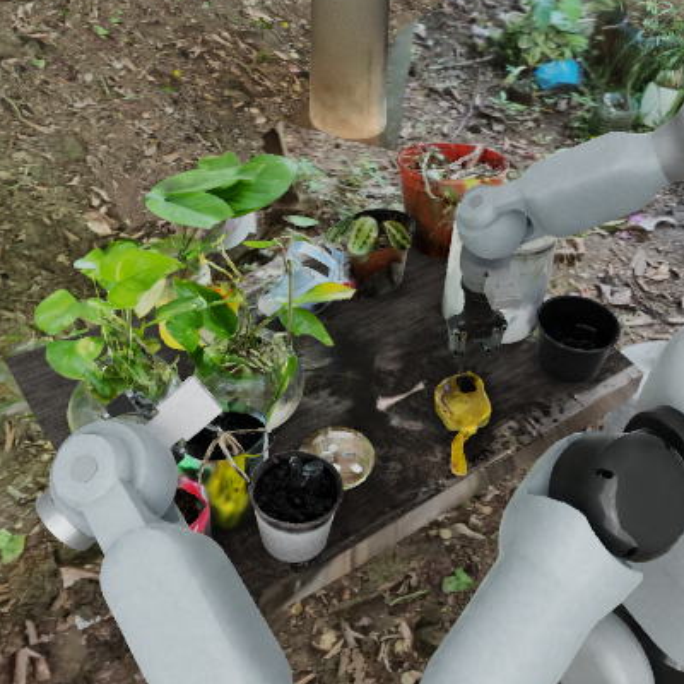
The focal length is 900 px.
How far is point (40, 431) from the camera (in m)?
2.19
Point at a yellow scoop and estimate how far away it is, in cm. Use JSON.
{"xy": [469, 407], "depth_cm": 144.5}
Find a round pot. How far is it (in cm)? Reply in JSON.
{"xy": [281, 483], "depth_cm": 117.0}
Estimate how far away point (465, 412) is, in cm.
143.7
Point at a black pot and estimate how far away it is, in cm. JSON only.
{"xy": [582, 363], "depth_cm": 147.1}
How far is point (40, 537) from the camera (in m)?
1.97
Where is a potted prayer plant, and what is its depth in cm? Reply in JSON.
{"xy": [383, 236], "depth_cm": 166.7}
